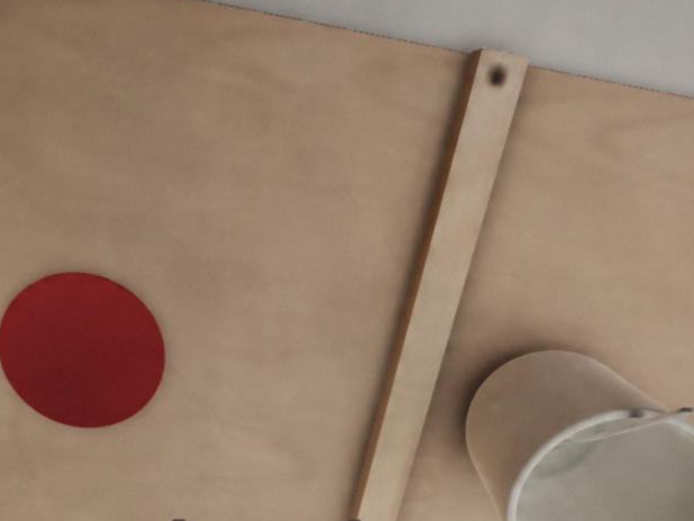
Q: Looking at this photo, what's the depth of the point at (118,133)?
A: 0.292 metres.
Q: In three-dimensional space, how far apart are the point at (665,115) and the spoon near (658,419)?
A: 0.156 metres.
Q: Between the red round coaster near (80,343) and the point at (262,192), what's the distance?
A: 0.125 metres.
Q: I need to know if the spoon near (658,419) is closer than 0.4 metres to the camera. Return a boolean.
A: True
Q: What's the spatial distance between the point at (359,191) and the point at (169,349)?
A: 0.129 metres.
